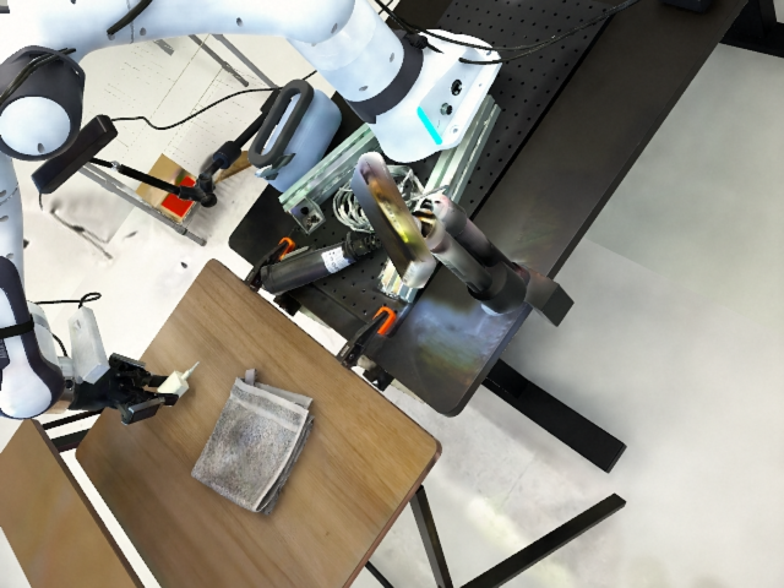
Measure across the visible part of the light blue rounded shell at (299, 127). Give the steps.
Real size ≈ 18.7 cm
Opposite edges: (269, 182), (320, 90)
Size in pixels = √((320 - 269)² + (182 - 90)²) = 105 px
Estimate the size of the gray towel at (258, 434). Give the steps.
Real size ≈ 18.2 cm
Opposite edges: (227, 498), (281, 389)
Size in pixels = √((281 - 227)² + (498 - 389)²) = 122 px
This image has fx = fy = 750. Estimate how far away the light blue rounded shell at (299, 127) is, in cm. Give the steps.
Depth = focal length × real size / size in pixels = 750 × 18.7 / 105 = 133.6 cm
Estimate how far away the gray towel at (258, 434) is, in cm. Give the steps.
Depth = focal length × real size / size in pixels = 750 × 18.2 / 122 = 111.9 cm
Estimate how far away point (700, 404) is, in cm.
154.3
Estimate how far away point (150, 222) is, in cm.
277.7
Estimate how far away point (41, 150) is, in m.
0.80
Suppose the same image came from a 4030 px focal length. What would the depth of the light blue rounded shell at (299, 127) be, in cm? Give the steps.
Depth = focal length × real size / size in pixels = 4030 × 18.7 / 105 = 717.7 cm
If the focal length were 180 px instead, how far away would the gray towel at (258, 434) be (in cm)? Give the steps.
Depth = focal length × real size / size in pixels = 180 × 18.2 / 122 = 26.9 cm
